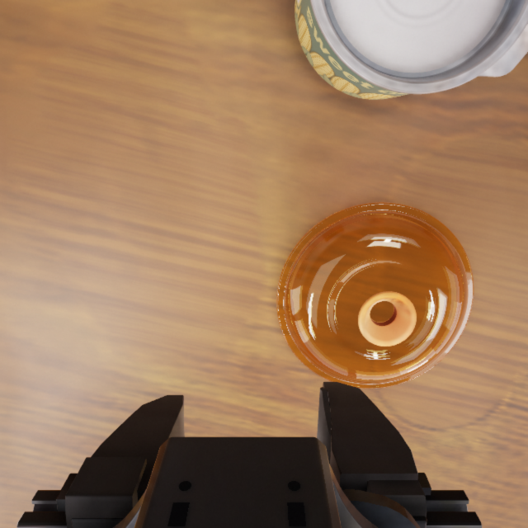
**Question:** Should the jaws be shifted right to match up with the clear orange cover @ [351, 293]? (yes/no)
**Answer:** Yes

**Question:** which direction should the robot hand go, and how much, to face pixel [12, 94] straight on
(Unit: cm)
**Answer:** 9.7 cm left / 9.9 cm up

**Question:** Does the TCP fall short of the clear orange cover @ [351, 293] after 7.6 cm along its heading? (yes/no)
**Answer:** No

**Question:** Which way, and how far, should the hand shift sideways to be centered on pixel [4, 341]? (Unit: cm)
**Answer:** 11.6 cm left

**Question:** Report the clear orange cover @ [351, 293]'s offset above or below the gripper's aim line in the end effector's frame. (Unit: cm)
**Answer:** 2.0 cm up

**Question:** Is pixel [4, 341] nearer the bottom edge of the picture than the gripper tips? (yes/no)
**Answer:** No

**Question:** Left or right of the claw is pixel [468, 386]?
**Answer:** Right

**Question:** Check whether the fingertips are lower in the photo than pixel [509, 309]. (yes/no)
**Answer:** Yes

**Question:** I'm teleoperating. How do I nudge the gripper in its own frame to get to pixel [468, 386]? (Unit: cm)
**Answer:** 10.2 cm right / 3.4 cm down / 7.5 cm forward

